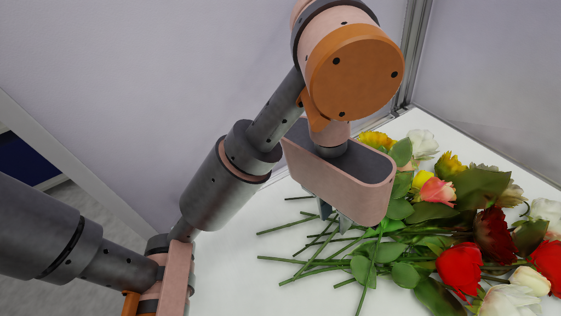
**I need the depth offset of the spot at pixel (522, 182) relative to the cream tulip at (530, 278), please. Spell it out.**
One hundred twenty-three millimetres.

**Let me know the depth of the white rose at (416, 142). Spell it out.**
Four hundred ninety millimetres.

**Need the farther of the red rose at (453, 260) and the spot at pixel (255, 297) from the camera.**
The spot at pixel (255, 297).

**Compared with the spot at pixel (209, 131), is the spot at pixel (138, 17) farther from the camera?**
No.

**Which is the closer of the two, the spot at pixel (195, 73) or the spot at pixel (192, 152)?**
The spot at pixel (195, 73).

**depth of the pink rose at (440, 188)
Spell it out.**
Four hundred sixteen millimetres.

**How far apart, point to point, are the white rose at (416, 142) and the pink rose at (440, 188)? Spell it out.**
One hundred four millimetres.

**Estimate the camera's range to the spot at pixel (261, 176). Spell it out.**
Two hundred fifty-seven millimetres.

